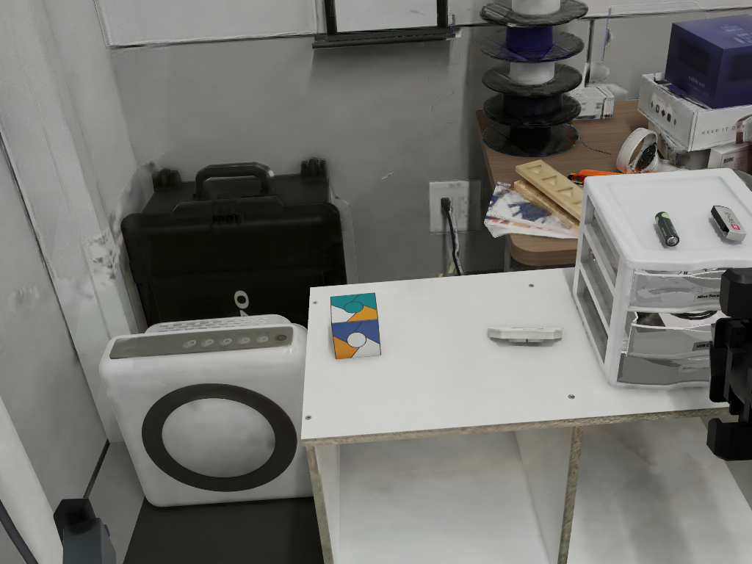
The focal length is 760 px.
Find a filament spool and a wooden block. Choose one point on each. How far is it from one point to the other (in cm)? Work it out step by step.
Filament spool: at (536, 114), depth: about 154.1 cm
Wooden block: at (557, 194), depth: about 131.9 cm
Difference across the image: about 19.0 cm
Depth difference = 154.1 - 131.9 = 22.2 cm
Straight-line distance = sqrt(difference across the image^2 + depth difference^2) = sqrt(19.0^2 + 22.2^2) = 29.2 cm
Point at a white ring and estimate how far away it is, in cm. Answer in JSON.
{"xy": [653, 164], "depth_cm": 141.7}
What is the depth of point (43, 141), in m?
1.488
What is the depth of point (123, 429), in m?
1.601
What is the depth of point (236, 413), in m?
1.565
